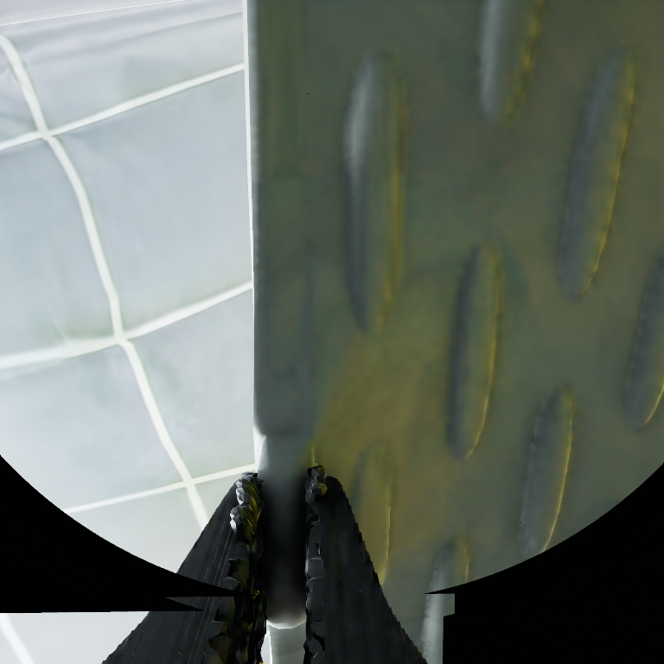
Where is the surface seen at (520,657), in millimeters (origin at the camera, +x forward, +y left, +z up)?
(17, -4, -7)

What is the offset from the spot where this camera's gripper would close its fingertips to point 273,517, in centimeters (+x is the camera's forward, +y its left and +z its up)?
(-1.0, 0.2, 0.0)

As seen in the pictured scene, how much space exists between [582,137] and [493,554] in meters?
0.090

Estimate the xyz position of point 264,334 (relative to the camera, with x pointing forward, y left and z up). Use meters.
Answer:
(0.115, 0.011, 0.000)

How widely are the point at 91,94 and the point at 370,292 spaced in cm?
47.7

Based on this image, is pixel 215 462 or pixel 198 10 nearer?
pixel 198 10

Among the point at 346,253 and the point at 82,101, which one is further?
the point at 82,101

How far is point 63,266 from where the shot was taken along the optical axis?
1.771 feet

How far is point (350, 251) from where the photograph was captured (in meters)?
0.118

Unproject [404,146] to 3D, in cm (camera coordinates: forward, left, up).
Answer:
(11.6, -1.1, 2.9)

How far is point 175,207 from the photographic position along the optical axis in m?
0.566

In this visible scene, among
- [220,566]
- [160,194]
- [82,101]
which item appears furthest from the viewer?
[160,194]

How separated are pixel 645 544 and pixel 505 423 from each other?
13.2cm

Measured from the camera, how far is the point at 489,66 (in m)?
0.111

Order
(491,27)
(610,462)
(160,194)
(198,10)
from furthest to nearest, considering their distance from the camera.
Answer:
(160,194), (198,10), (610,462), (491,27)

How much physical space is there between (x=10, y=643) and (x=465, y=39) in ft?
1.994

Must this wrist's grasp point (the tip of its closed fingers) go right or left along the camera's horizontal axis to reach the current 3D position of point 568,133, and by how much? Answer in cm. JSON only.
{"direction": "right", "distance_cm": 4.6}

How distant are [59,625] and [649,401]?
0.553 m

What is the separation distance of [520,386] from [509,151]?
0.046 metres

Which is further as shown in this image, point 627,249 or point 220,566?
point 627,249

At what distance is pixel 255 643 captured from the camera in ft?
0.339

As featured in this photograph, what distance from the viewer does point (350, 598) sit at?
0.080 metres

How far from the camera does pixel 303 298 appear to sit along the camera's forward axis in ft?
0.383

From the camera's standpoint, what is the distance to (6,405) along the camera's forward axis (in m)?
0.526

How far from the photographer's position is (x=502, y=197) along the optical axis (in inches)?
4.89

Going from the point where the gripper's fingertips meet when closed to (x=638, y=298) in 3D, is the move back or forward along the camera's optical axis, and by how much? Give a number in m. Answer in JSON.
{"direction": "forward", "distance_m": 0.025}

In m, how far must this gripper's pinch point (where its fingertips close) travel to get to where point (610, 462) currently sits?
0.079
